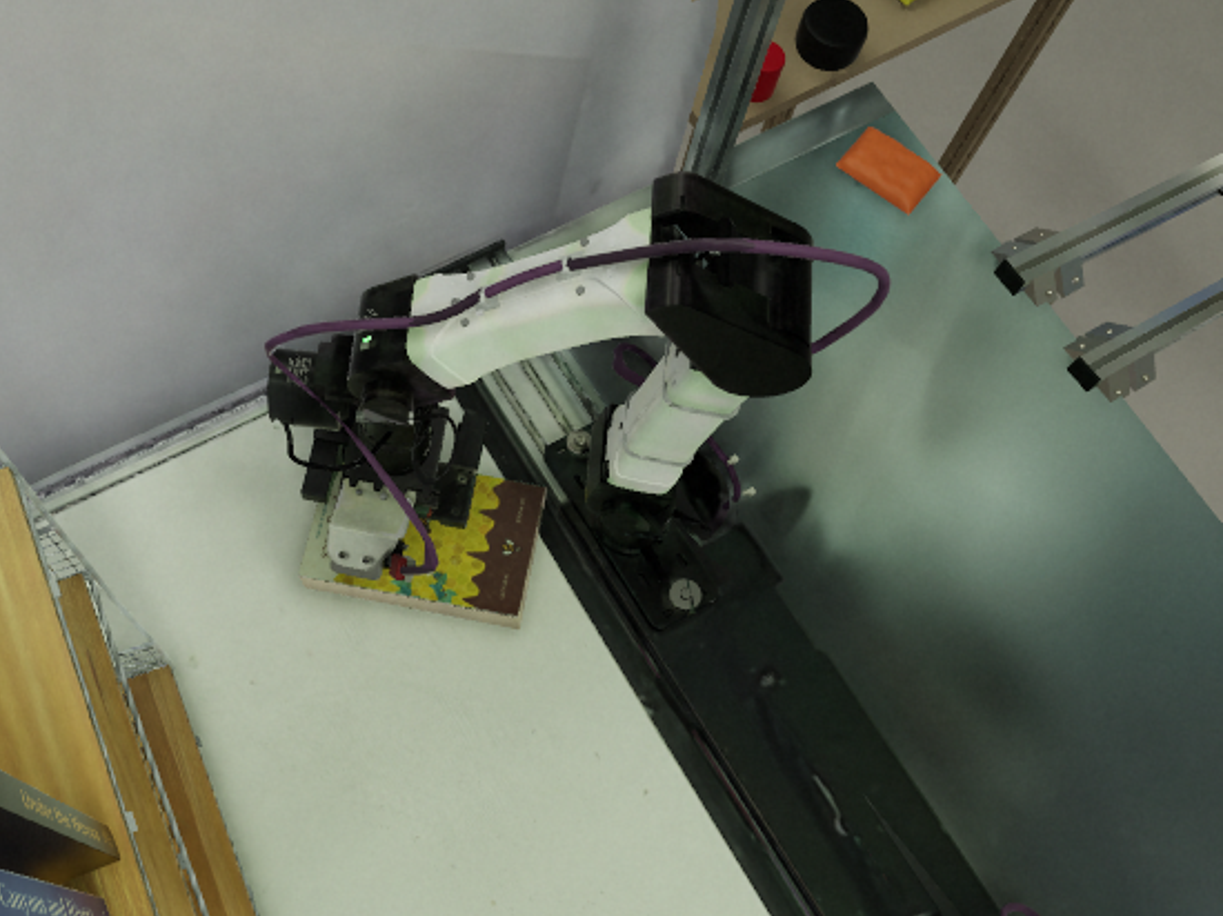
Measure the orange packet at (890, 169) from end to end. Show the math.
Physical span ≈ 8.9 cm
Opposite edges: (852, 144), (925, 193)
Apparent span = √((925 - 852)² + (193 - 144)²) = 88 px
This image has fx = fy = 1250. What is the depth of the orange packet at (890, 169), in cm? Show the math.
Depth = focal length · physical span / apparent span = 1250 · 8.9 / 88 = 126.4 cm
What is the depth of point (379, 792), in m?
1.040
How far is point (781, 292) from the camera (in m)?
0.749
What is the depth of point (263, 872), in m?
1.013
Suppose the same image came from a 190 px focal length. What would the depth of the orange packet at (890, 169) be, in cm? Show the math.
Depth = focal length · physical span / apparent span = 190 · 8.9 / 88 = 19.2 cm
